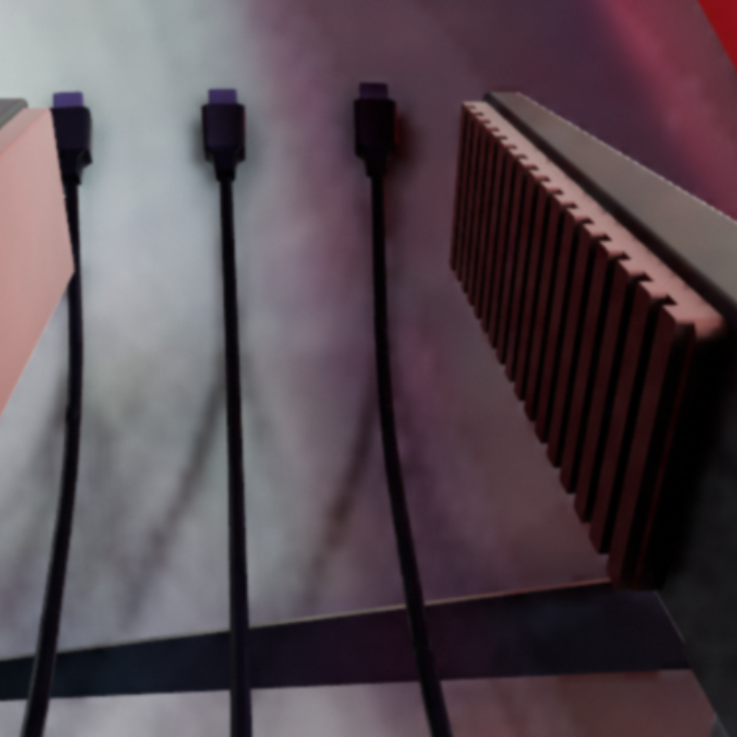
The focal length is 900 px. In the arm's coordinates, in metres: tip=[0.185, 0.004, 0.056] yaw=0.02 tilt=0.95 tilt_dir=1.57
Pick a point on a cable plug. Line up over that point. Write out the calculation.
Cable plug: pixel (374, 108)
Going straight down, the gripper lands at: (262, 412)
Gap right in the picture ≈ 0.027 m
Gap up in the picture ≈ 0.072 m
Picture right, in the arm's axes = (cos(yaw), sin(yaw)) = (cos(0.02), sin(0.02)) = (1.000, 0.020)
Picture up, in the arm's axes = (-sin(yaw), cos(yaw)) = (-0.020, 1.000)
Move = gap right · picture right + gap up · picture up = 0.027 · (1.000, 0.020) + 0.072 · (-0.020, 1.000) = (0.026, 0.073) m
Target = tip + move = (0.185, 0.004) + (0.026, 0.073) = (0.211, 0.077) m
Distance to move = √(0.026² + 0.073²) = 0.077 m
Lined up before moving (within 0.02 m)? 0.077 ≥ 0.02, so no
